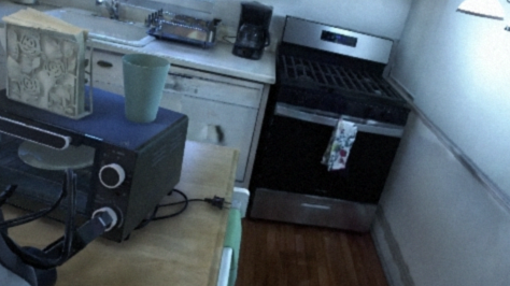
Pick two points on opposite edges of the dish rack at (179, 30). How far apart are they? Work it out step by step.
Physical size ≈ 40.8 cm
Opposite edges: (147, 21), (217, 39)
Apparent size = √((217 - 147)² + (39 - 21)²) = 72 px
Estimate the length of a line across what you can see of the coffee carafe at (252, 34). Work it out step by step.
Physical size ≈ 19.5 cm
Opposite edges: (238, 34), (270, 34)
Apparent size = 270 - 238 = 32 px
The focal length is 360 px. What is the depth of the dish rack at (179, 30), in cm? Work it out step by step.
Distance = focal length · physical size / apparent size = 360 · 40.8 / 72 = 204.0 cm
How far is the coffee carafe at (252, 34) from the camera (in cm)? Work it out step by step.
Distance = focal length · physical size / apparent size = 360 · 19.5 / 32 = 219.4 cm
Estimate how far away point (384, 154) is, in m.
2.12
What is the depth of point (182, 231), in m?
0.78
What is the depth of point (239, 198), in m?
1.07
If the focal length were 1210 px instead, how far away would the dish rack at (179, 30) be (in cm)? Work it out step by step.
Distance = focal length · physical size / apparent size = 1210 · 40.8 / 72 = 685.7 cm
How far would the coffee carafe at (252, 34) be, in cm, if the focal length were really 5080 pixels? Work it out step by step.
Distance = focal length · physical size / apparent size = 5080 · 19.5 / 32 = 3095.6 cm
